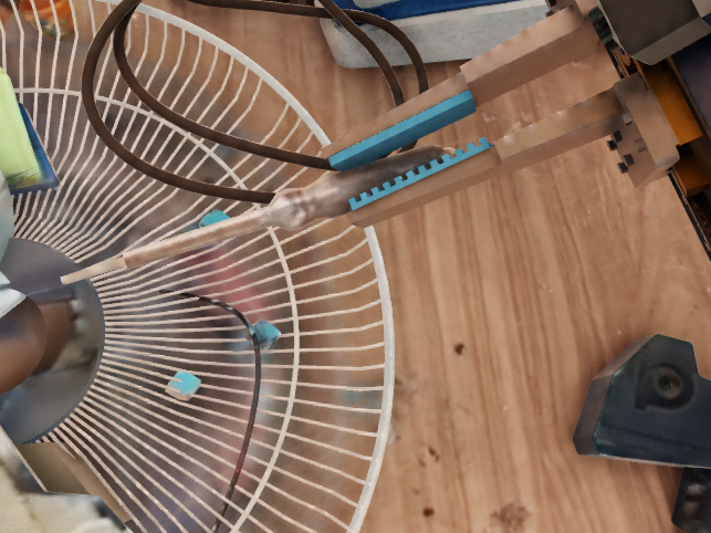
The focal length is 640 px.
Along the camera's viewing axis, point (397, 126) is 19.8 centimeters out.
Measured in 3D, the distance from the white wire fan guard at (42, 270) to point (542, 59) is 21.6 centimeters.
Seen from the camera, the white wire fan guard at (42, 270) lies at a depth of 27.0 centimeters.
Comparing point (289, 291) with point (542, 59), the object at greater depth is point (289, 291).
